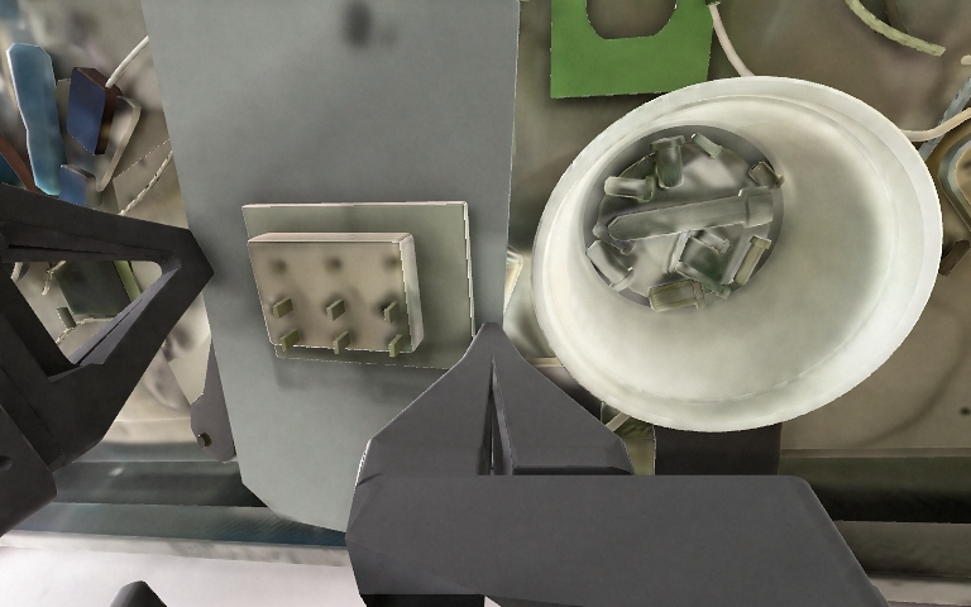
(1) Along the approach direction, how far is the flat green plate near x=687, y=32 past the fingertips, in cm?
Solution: About 9.5 cm, forward only.
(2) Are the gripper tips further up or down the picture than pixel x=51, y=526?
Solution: In the picture, the gripper tips appear further up.
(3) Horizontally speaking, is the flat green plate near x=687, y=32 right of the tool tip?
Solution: yep
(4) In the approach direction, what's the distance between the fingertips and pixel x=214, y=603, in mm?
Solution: Around 8 mm forward.
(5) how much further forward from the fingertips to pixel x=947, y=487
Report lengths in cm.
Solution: 2.1 cm from the fingertips.
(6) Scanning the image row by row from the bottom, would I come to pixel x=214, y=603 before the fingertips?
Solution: Yep.
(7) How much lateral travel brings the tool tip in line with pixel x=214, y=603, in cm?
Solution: Roughly 16.5 cm left for pixel x=214, y=603.
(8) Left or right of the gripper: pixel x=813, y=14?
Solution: I'd say right.
